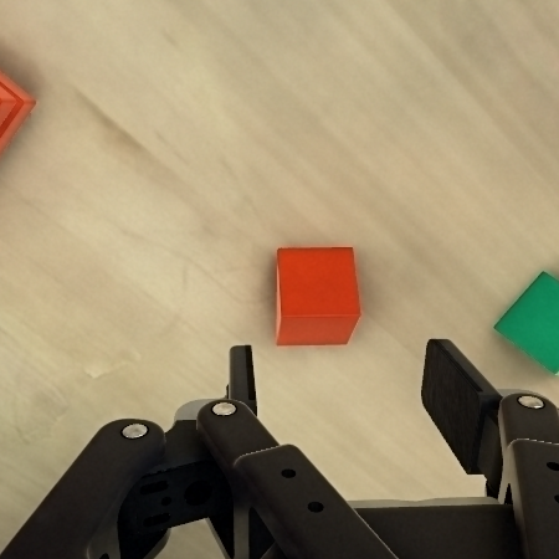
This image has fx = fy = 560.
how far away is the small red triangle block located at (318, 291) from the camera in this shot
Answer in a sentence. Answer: The camera depth at the small red triangle block located at (318, 291) is 209mm.
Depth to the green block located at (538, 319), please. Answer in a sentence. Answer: In this image, the depth of the green block located at (538, 319) is roughly 227mm.
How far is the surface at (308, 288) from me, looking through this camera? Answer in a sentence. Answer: The surface at (308, 288) lies at roughly 210mm from the camera.
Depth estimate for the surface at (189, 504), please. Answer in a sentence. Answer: The z-distance from the camera to the surface at (189, 504) is 113mm.
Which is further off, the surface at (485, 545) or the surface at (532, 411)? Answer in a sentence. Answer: Measured from the camera, the farther of the surface at (485, 545) and the surface at (532, 411) is the surface at (532, 411).
